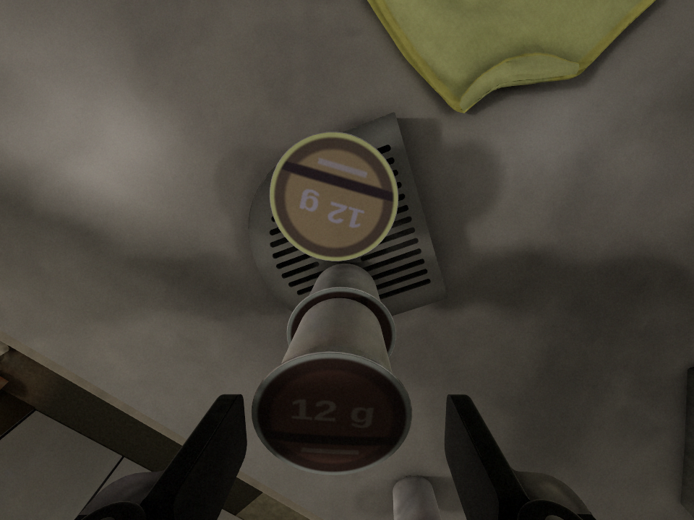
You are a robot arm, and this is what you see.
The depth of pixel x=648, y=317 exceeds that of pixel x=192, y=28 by 4.8 cm.
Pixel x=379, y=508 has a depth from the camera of 29.1 cm.
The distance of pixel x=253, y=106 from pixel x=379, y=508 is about 35.1 cm.
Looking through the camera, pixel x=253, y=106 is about 17.7 cm away.
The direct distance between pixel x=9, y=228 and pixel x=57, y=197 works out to 4.1 cm.
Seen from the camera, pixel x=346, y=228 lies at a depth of 11.9 cm.
